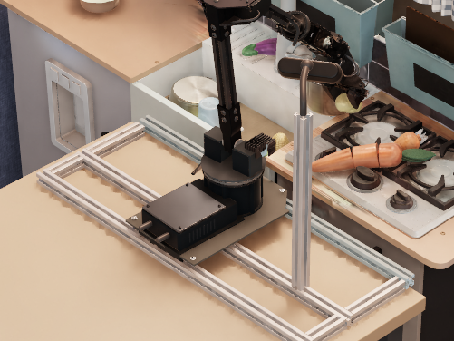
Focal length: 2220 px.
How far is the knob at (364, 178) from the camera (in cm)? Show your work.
Real size ≈ 4.7 cm
Edge pixels: (352, 173), (378, 185)
Apparent size = √((378 − 352)² + (185 − 173)²) = 29 px
Depth = focal length × real size / apparent size = 2220 × 4.7 / 29 = 359.8 cm
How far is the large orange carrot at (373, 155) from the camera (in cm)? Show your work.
Real size ≈ 18.1 cm
Edge pixels: (315, 161), (429, 151)
Apparent size = √((429 − 315)² + (161 − 151)²) = 114 px
Depth = focal length × real size / apparent size = 2220 × 18.1 / 114 = 352.5 cm
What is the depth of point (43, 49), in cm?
394.0
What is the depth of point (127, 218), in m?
3.461
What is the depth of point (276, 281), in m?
3.321
